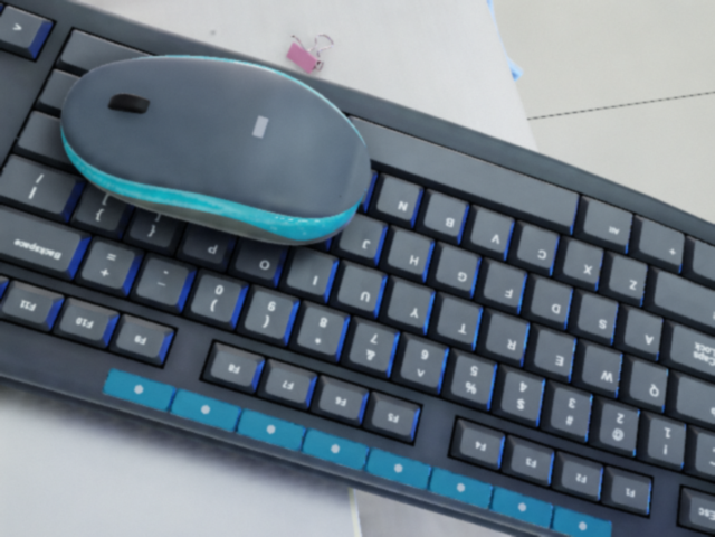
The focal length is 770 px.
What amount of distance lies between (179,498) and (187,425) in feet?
0.09

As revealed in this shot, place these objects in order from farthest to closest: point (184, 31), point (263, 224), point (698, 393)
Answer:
point (184, 31), point (698, 393), point (263, 224)

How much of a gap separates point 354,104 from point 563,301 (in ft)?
0.37

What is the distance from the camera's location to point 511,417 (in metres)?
0.28

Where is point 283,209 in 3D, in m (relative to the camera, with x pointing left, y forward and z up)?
(0.024, 0.247, 0.019)

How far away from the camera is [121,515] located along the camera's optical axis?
0.26m

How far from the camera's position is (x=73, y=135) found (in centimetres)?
25.3

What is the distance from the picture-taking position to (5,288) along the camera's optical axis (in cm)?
25.6

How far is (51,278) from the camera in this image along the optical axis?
261 mm

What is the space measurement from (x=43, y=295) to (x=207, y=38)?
185 mm

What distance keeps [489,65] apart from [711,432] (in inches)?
8.67

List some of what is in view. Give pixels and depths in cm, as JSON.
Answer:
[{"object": "small pink binder clip", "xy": [312, 63], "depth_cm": 38.8}]

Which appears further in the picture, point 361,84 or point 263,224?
point 361,84

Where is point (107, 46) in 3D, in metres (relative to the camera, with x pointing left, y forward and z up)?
(0.094, 0.289, 0.083)

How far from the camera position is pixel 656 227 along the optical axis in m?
0.31

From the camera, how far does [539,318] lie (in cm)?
28.9

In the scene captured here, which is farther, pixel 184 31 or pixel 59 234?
pixel 184 31

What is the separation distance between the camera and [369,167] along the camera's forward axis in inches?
10.46
